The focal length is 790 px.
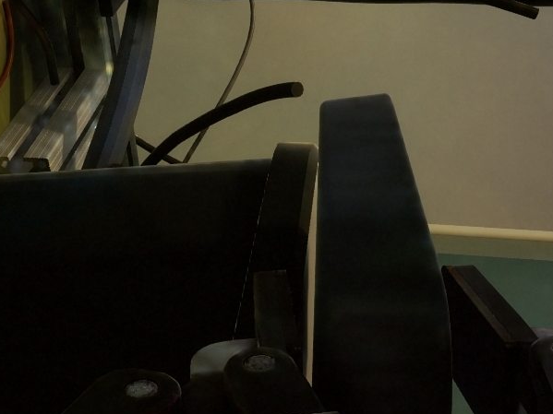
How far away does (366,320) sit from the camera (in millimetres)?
142

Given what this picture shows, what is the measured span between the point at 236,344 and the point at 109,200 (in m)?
0.223

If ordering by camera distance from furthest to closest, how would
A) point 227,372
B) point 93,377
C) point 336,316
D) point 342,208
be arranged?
point 93,377, point 342,208, point 336,316, point 227,372

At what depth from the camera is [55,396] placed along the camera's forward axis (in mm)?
261

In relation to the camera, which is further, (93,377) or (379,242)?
(93,377)

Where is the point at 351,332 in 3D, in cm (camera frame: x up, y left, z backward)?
(-2.2, -1.3, -14.1)

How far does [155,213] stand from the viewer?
0.339 meters

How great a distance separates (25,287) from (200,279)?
7.2 cm

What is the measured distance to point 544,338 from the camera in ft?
0.427

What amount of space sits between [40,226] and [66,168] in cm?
12.1

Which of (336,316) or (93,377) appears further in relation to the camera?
(93,377)

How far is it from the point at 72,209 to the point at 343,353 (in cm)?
23.5

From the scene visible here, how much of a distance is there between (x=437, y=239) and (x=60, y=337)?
103.6 cm

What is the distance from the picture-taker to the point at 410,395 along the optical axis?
0.136m

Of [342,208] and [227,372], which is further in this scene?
[342,208]

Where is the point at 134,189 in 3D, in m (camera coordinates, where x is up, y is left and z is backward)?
(0.008, 0.065, -0.356)

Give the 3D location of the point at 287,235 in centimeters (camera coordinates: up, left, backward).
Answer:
(-1.1, -0.4, -30.4)

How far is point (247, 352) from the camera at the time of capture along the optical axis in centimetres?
12.6

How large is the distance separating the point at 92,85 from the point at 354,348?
0.390 meters

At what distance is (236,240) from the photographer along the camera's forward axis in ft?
1.039

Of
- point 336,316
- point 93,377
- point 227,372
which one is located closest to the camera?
point 227,372

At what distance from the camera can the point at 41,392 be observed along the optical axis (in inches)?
10.38

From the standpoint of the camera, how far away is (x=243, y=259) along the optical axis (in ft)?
1.005
